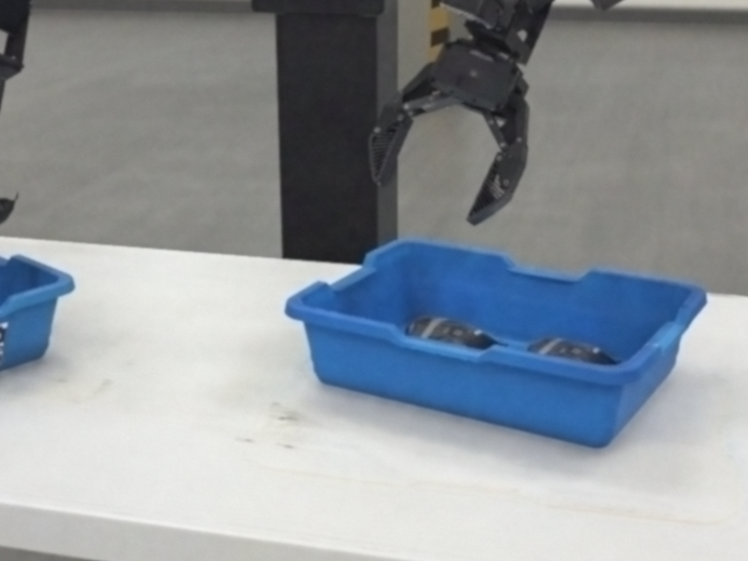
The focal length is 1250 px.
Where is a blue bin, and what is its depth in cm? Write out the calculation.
Position in the image: (352, 325)
Edges: (284, 307), (672, 370)
Size in the image = √((672 − 284)² + (370 − 307)²) = 393 px
True size ≈ 33.7 cm
Distance = focal length × true size / size in the image = 1250 × 33.7 / 393 = 107.2 cm
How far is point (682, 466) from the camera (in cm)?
96.4
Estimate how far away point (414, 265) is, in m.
1.264
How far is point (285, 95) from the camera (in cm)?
179.9
